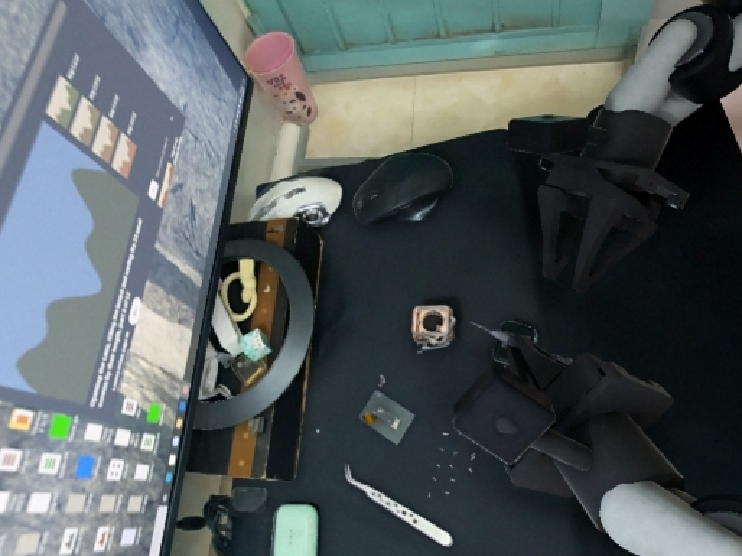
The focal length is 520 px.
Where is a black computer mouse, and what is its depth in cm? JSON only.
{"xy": [396, 188], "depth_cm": 61.7}
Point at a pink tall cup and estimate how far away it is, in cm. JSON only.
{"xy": [293, 90], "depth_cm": 98.8}
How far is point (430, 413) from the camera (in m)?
0.53
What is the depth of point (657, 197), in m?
0.42
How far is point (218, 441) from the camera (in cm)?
51.8
